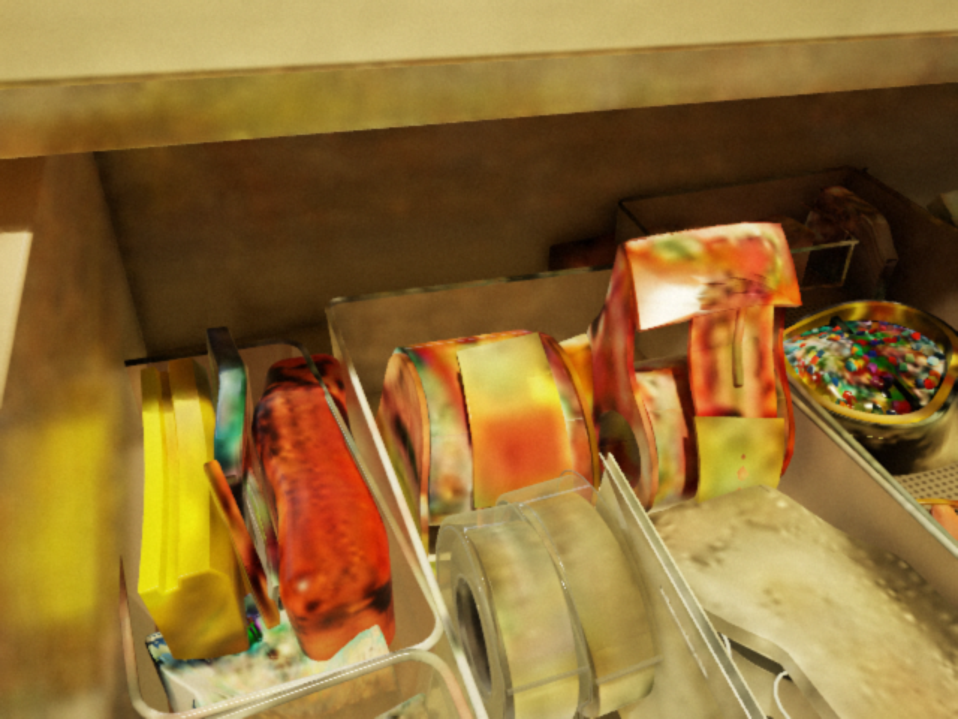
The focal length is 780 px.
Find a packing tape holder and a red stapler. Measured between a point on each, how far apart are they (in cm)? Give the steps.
Packing tape holder: pixel (723, 381), depth ≈ 24.9 cm
Red stapler: pixel (333, 545), depth ≈ 21.6 cm
Offset in the image plane ≈ 12.8 cm
Depth offset = 24.9 - 21.6 = 3.3 cm
Straight-line distance = sqrt(offset in the image plane^2 + depth offset^2) = sqrt(12.8^2 + 3.3^2) = 13.2 cm
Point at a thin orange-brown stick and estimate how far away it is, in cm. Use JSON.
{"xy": [259, 583], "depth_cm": 21.7}
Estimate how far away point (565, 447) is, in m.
0.245
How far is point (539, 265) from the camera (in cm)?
40.4
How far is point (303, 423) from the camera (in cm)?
25.9
